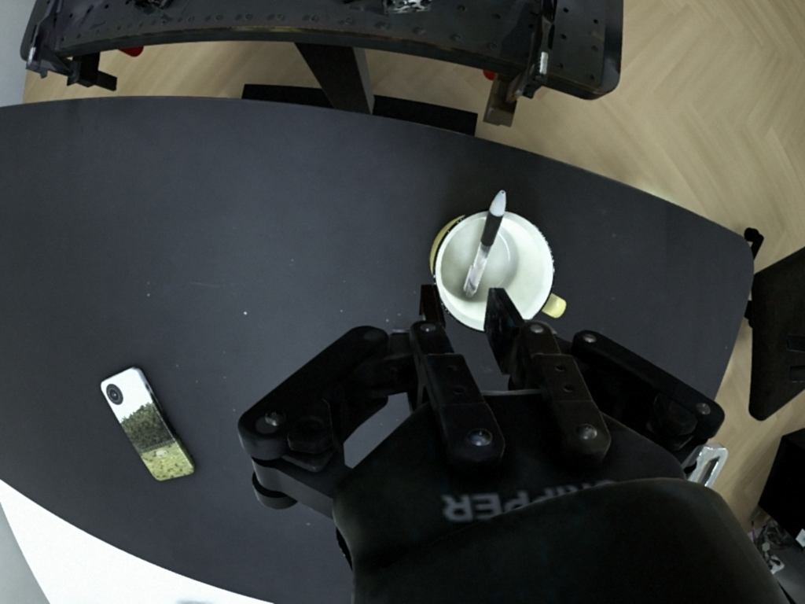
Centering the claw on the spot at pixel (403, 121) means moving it 0.8 inches to the left and 3.2 inches up.
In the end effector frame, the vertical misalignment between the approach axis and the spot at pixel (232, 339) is 4.8 inches down.
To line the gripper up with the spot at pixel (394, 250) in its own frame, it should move 1.2 inches to the left and 1.5 inches down.
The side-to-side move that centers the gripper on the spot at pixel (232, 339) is 7.8 inches to the left.
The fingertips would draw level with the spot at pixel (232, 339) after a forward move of 7.0 inches.
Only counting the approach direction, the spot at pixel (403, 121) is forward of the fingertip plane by 8.7 inches.
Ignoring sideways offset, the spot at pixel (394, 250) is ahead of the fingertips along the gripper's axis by 7.7 inches.
